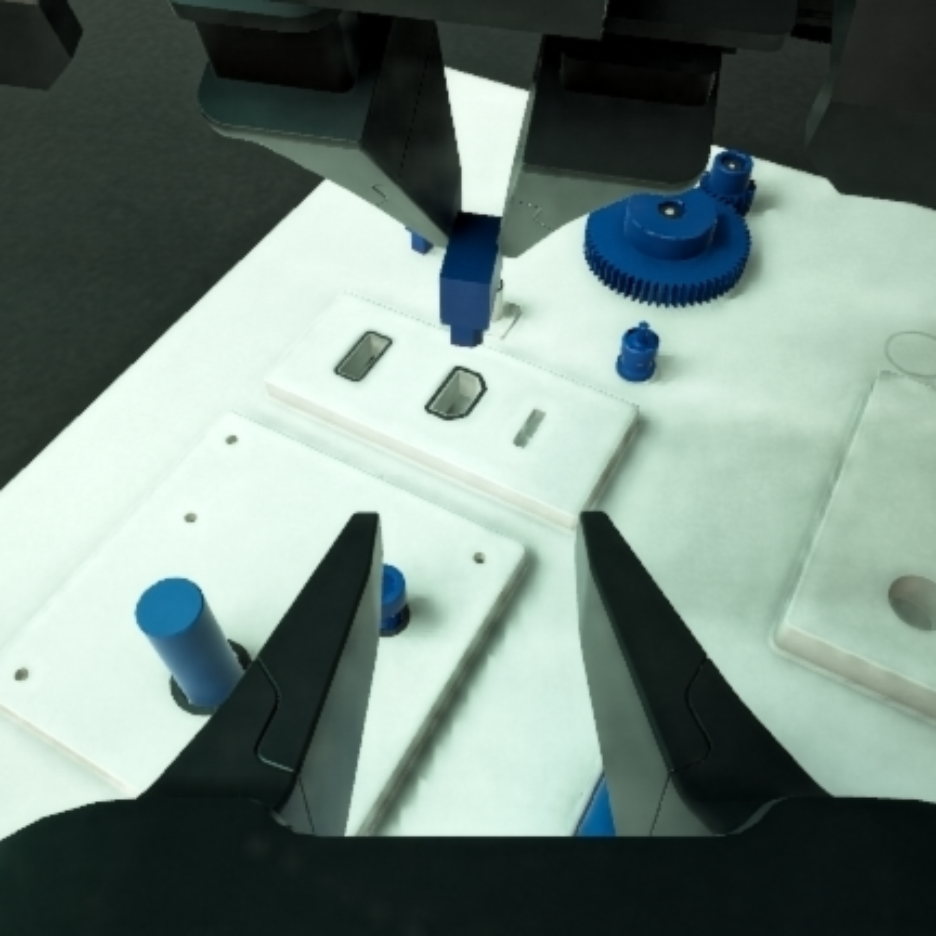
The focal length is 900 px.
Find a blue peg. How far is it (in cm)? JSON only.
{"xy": [204, 642], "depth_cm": 21.3}
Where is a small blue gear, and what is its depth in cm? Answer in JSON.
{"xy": [722, 180], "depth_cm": 35.2}
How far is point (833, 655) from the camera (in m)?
0.241
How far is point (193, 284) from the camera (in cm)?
35.3
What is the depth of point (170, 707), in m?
0.235
